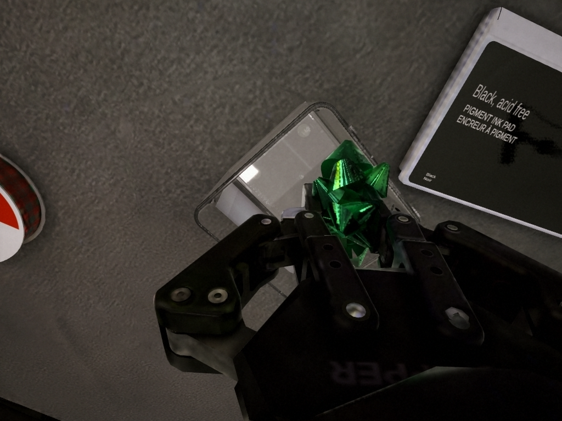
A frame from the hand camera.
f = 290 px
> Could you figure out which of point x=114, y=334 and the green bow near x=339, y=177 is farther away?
Point x=114, y=334
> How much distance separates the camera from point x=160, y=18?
189 mm
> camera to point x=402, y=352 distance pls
70 mm
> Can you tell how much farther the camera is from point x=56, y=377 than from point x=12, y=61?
161 mm
